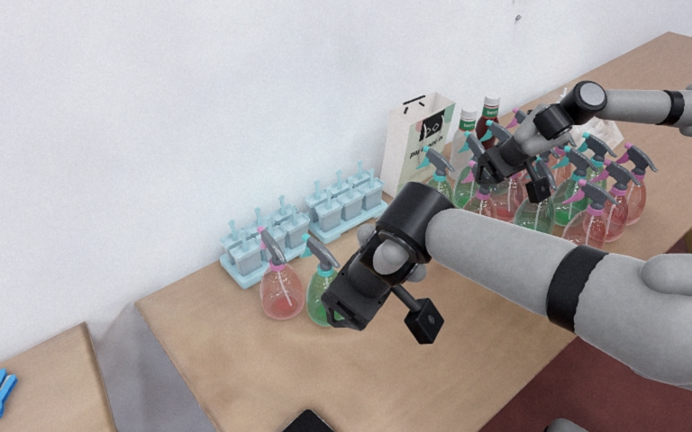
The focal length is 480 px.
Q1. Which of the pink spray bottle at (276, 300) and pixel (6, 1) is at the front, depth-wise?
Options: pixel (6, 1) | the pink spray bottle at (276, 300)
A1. pixel (6, 1)

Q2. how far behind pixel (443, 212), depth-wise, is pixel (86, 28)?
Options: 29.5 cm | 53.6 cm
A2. 29.5 cm

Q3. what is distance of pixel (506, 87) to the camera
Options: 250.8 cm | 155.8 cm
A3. 155.8 cm

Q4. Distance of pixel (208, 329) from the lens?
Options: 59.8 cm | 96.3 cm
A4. 96.3 cm

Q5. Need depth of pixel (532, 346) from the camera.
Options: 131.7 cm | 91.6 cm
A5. 91.6 cm

